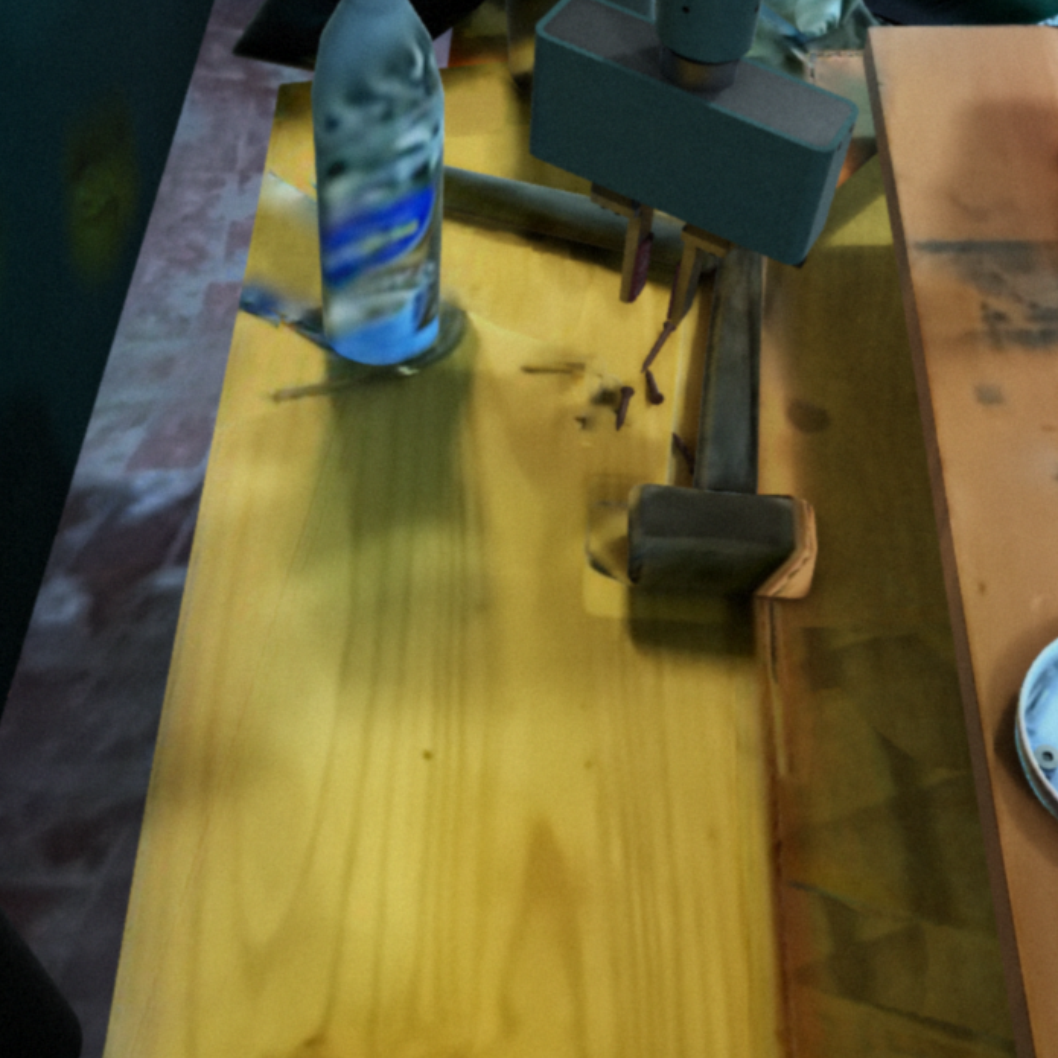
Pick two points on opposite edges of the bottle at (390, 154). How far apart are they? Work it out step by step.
Physical size ≈ 6.3 cm
Endpoints: (315, 154), (444, 154)
Apparent size = 444 - 315 = 129 px
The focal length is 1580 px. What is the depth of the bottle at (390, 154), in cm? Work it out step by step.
Depth = focal length * physical size / apparent size = 1580 * 6.3 / 129 = 77.2 cm
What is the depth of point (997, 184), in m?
0.805
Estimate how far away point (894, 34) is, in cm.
88.0
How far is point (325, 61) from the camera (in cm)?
75.0
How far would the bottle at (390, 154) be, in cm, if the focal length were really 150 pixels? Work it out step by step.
Depth = focal length * physical size / apparent size = 150 * 6.3 / 129 = 7.3 cm
